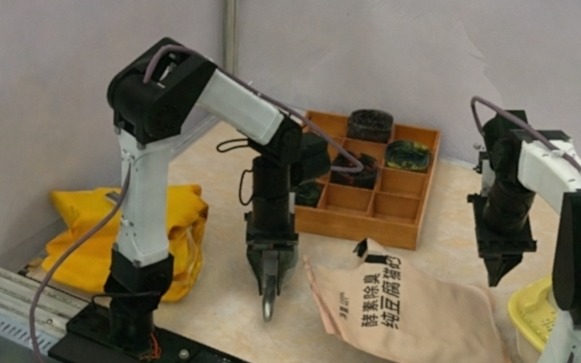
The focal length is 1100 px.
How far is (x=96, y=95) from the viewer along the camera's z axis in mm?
1921

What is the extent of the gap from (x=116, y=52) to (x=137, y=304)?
562 mm

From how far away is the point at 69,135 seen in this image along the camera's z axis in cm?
188.4

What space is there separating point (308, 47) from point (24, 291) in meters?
0.79

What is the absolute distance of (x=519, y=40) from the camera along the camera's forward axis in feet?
6.50

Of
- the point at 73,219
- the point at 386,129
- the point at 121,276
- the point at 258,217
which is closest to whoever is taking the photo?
the point at 121,276

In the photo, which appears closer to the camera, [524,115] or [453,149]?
[524,115]

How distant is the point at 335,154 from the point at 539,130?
30.54 inches

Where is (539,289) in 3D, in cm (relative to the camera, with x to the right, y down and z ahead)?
(36.8, 16.0, 161.5)

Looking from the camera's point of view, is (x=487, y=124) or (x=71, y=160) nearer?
(x=487, y=124)

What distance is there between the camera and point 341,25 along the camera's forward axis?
7.048 feet

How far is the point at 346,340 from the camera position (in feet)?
4.94

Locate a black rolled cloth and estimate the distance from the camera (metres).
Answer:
[367, 118], 2.108 metres

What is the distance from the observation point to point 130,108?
142.7 centimetres

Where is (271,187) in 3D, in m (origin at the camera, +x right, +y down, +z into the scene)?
(-0.029, 0.010, 1.659)

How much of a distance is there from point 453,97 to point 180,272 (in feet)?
2.25

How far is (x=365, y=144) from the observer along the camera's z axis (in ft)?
6.85

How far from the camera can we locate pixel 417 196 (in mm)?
2011
